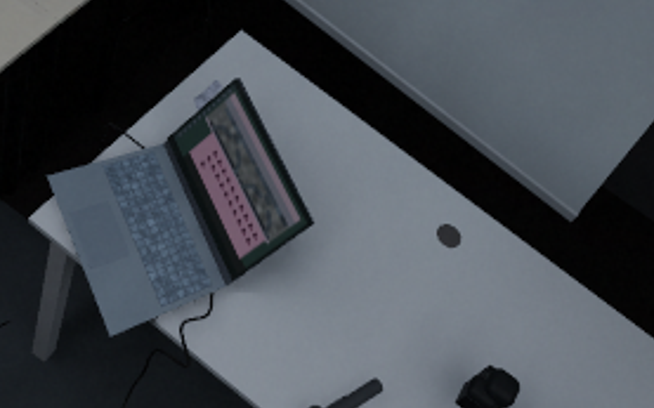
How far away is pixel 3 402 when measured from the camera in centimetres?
221.3

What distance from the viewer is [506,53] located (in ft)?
6.40

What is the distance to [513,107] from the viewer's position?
2040mm

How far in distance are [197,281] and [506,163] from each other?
846 millimetres

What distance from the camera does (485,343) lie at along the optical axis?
72.53 inches

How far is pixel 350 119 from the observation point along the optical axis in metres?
2.00

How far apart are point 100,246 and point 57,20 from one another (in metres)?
0.52

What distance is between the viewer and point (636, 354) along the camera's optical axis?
1.95 metres

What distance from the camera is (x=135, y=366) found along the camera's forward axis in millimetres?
2356

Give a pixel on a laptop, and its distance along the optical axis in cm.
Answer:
(157, 218), 172.3 cm

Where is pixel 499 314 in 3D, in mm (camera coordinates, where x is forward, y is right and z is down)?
(1884, 347, 220)

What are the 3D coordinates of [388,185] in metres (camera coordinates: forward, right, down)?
(1.951, 0.131, -0.043)

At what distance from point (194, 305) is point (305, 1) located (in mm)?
872

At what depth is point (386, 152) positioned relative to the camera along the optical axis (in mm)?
1992

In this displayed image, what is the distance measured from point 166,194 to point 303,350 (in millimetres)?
393
